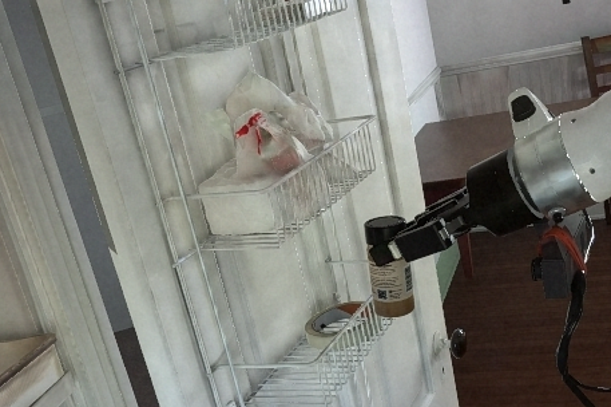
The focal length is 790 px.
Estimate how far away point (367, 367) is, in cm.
122.6
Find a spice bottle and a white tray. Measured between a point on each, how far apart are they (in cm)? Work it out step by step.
Spice bottle: pixel (395, 304), depth ≈ 84.0 cm
White tray: pixel (8, 394), depth ≈ 65.6 cm
Difference across the image ≈ 33.8 cm
Depth difference = 84.0 - 65.6 = 18.4 cm
Straight-line distance = √(difference across the image² + depth difference²) = √(33.8² + 18.4²) = 38.5 cm
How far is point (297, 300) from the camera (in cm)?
104.3
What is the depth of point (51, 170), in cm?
73.8
